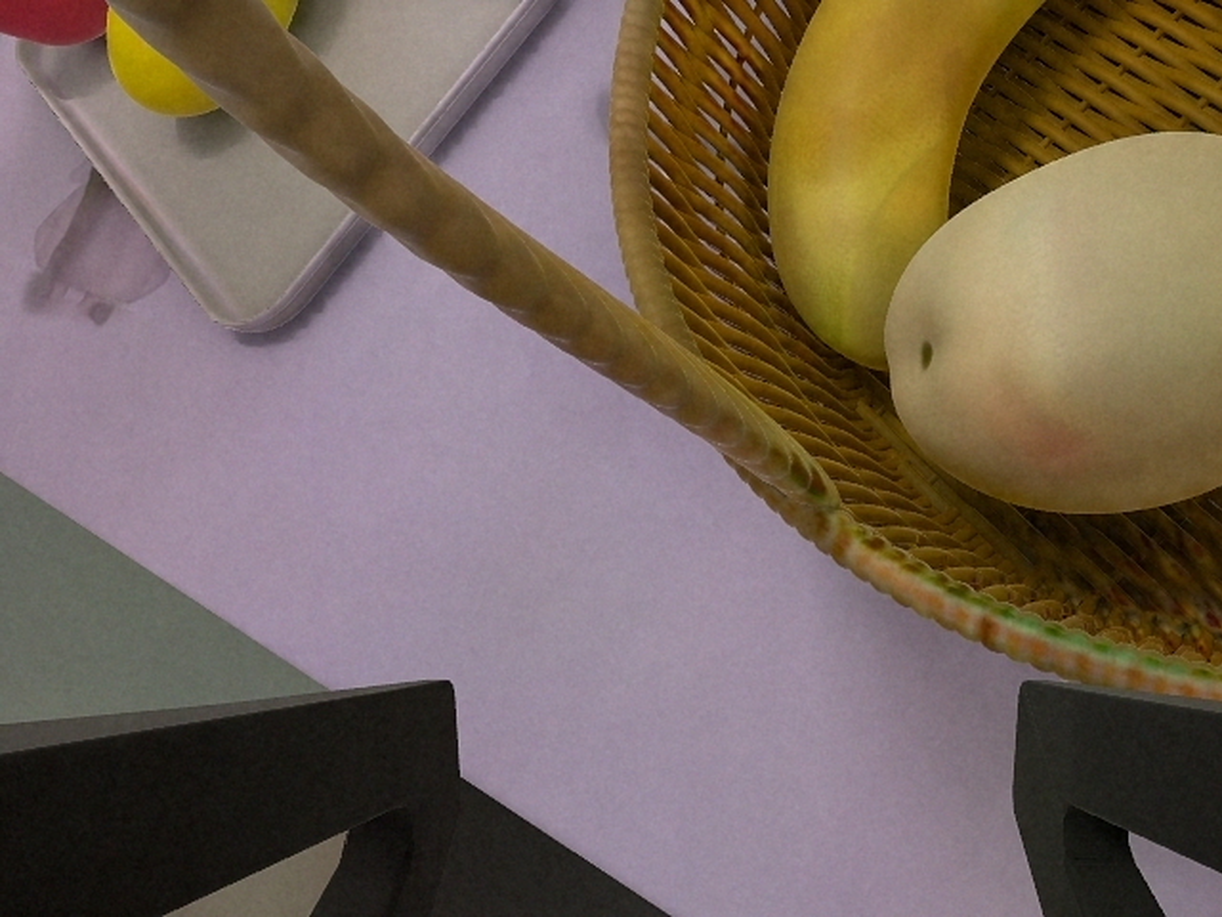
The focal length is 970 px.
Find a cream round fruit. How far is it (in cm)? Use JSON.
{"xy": [1175, 327], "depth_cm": 15.1}
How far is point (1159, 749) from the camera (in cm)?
6.8
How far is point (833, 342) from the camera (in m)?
0.223
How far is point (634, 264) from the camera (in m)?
0.178
